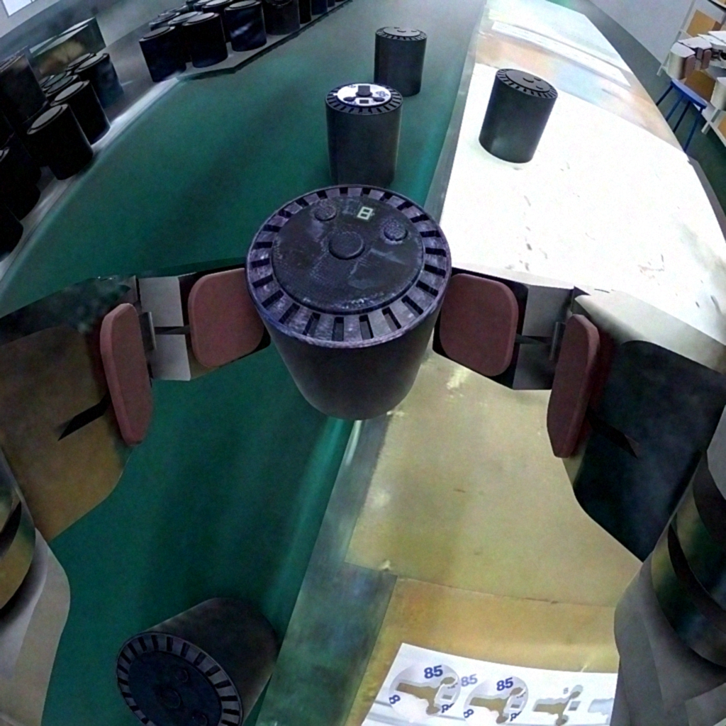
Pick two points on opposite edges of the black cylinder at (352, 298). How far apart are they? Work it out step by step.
True size ≈ 5.8 cm
Endpoints: (273, 340), (450, 248)
Size in pixels = √((450 − 273)² + (340 − 248)²) = 199 px
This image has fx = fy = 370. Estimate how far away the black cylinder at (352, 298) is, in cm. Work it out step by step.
Distance = focal length × true size / size in pixels = 370 × 5.8 / 199 = 10.8 cm
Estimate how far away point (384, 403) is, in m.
0.151
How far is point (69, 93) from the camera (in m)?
0.270
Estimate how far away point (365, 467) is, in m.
0.206
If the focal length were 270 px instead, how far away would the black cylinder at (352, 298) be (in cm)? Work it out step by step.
Distance = focal length × true size / size in pixels = 270 × 5.8 / 199 = 7.9 cm
